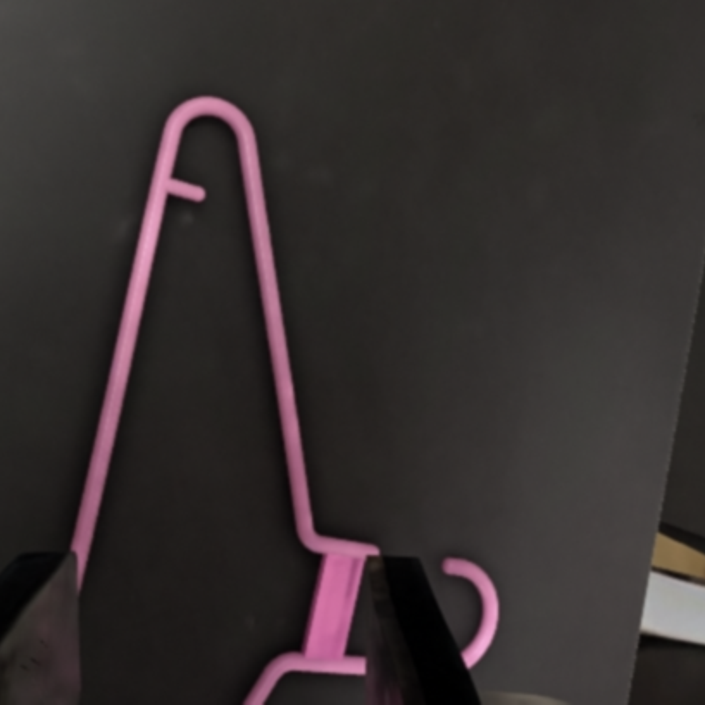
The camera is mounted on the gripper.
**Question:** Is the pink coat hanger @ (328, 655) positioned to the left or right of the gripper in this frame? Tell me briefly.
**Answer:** The pink coat hanger @ (328, 655) lies to the gripper's right.

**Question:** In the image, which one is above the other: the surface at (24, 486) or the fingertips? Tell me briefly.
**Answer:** The surface at (24, 486) appears above the fingertips in the image.

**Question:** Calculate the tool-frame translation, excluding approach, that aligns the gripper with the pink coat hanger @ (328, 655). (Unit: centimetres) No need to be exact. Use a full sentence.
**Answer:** It's 3 cm right and 12 cm down in the gripper's frame.

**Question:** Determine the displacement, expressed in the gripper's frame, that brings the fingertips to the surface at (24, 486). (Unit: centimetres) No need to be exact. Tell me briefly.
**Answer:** You'd move 9 cm left, 4 cm down and 17 cm forward.

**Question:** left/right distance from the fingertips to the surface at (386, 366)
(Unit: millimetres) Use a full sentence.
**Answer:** For the fingers to line up with the surface at (386, 366), the hand should shift 53 mm right.

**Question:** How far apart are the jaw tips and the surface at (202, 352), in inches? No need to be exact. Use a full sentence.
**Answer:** The distance from the fingertips to the surface at (202, 352) is 8 in.

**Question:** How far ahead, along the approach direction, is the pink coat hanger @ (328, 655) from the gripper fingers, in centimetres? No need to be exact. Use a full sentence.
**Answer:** The axial distance from the jaws to the pink coat hanger @ (328, 655) is 21 cm.

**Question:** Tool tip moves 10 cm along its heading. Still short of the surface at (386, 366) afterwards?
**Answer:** Yes

